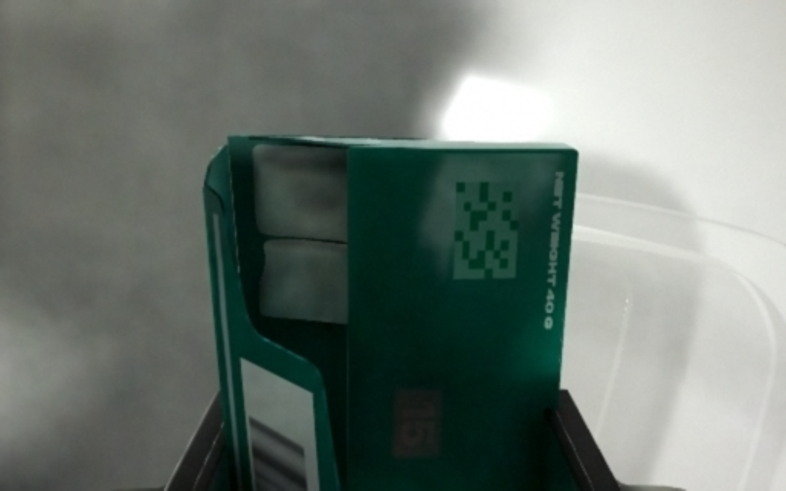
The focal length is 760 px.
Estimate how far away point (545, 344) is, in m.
0.120
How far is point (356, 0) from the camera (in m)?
0.214
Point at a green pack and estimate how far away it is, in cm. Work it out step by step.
Location: (352, 341)
Endpoints: (213, 313), (564, 313)
Apparent size = 564 − 213 = 351 px
True size ≈ 5.3 cm
Distance = focal length × true size / apparent size = 760 × 5.3 / 351 = 11.5 cm
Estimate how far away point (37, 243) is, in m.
0.229
